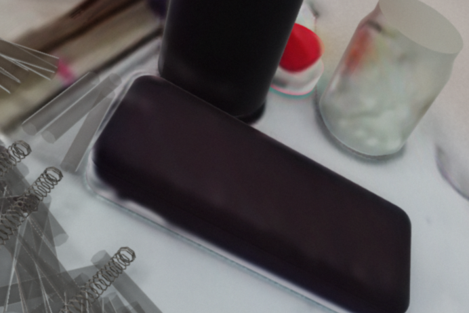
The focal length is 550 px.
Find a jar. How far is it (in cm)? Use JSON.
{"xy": [371, 91], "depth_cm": 31.2}
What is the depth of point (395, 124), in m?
0.325
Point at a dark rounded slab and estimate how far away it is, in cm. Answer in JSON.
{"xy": [172, 170], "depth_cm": 24.8}
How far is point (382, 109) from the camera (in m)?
0.316
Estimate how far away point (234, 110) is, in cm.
31.0
